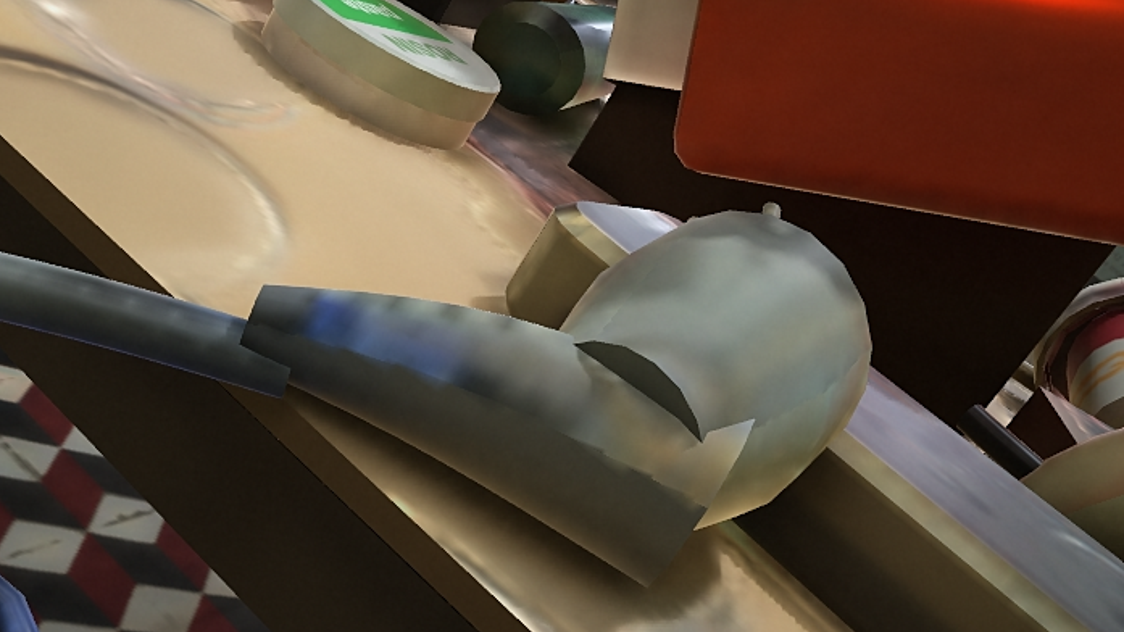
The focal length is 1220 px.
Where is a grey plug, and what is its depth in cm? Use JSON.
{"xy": [724, 313], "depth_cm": 15.7}
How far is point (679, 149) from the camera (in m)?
0.278
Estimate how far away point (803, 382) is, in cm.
16.0
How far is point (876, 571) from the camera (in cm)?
18.6
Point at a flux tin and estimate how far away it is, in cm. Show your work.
Position in the image: (353, 31)
Edges: (273, 0), (482, 119)
Span in the image = sqrt((482 - 273)^2 + (119 - 0)^2) = 241 px
Actual span ≈ 5.8 cm
Distance from the camera = focal length * actual span / span in the image = 1220 * 5.8 / 241 = 29.4 cm
